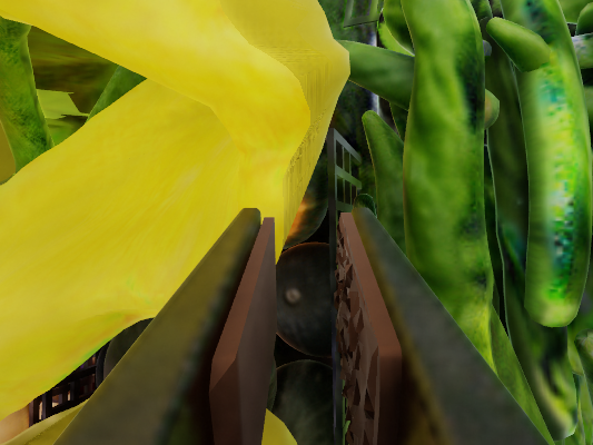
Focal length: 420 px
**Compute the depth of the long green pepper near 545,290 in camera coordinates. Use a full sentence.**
The estimated depth of the long green pepper near 545,290 from the camera is 18.0cm.

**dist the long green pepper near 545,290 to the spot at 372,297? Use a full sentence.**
The distance separating the long green pepper near 545,290 and the spot at 372,297 is roughly 16.8cm.

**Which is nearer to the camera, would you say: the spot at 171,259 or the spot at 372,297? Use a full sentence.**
In the depth comparison of the spot at 171,259 and the spot at 372,297, the closer one is the spot at 372,297.

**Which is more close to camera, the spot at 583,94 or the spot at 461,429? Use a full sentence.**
Out of the spot at 583,94 and the spot at 461,429, closest to the camera is the spot at 461,429.

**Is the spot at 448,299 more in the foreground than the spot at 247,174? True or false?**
false

